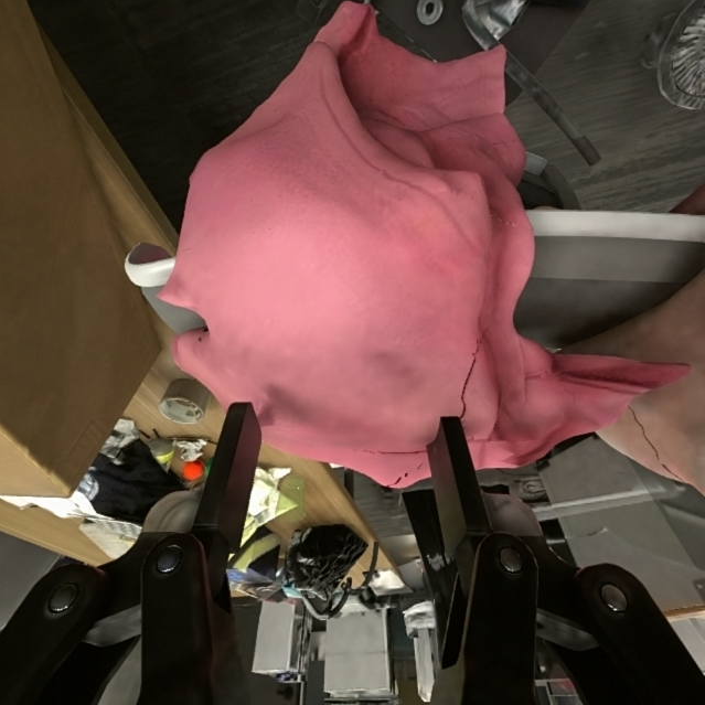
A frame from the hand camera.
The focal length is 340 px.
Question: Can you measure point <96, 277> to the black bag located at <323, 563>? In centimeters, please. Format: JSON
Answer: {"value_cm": 97.7}

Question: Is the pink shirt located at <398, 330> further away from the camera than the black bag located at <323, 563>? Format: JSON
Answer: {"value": false}

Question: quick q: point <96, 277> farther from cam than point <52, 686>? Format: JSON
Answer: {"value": true}

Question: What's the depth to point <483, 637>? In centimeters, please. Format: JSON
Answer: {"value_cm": 6.2}

